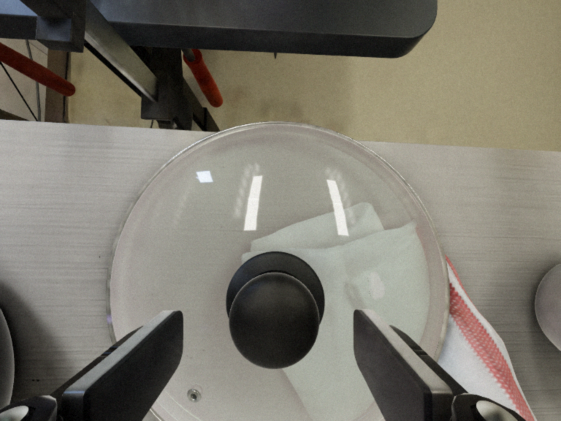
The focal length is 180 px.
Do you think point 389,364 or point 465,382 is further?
point 465,382

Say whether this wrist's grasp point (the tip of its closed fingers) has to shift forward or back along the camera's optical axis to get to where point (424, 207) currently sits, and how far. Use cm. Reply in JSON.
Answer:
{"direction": "forward", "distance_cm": 5.1}

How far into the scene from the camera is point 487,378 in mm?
117

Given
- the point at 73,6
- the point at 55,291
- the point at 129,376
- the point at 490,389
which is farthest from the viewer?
the point at 55,291

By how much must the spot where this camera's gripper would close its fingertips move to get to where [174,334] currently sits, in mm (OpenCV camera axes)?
(-35, -4, -14)

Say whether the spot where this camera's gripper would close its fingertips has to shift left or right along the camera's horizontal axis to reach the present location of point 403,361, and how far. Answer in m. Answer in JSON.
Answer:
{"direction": "right", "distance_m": 0.036}

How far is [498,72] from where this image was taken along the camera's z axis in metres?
1.175

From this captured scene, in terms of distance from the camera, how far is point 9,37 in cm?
11.6

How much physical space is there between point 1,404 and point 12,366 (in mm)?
21

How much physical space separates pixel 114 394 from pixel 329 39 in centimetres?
18.0

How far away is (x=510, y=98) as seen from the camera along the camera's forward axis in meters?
1.178

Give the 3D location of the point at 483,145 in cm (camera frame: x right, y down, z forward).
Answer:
(127.4, -41.1, 116.2)

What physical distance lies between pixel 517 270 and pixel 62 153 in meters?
0.399

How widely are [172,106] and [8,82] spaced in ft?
4.156

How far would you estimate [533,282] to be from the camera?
6.66 inches

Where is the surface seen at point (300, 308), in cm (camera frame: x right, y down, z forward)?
(0.9, 4.6, 8.6)

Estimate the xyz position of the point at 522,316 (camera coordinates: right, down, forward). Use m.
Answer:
(0.220, 0.096, 0.168)

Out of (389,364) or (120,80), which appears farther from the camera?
(120,80)

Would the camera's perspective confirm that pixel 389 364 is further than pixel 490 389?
No

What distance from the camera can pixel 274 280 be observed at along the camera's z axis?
9.0 centimetres

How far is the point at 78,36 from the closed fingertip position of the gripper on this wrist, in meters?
0.156

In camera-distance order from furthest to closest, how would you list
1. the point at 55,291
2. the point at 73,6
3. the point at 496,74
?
1. the point at 496,74
2. the point at 55,291
3. the point at 73,6

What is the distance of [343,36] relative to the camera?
0.113 metres

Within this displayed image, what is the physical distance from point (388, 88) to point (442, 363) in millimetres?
1416

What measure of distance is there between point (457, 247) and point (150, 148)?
0.276 metres

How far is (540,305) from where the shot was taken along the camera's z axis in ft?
0.524

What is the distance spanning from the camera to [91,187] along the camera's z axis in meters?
0.145
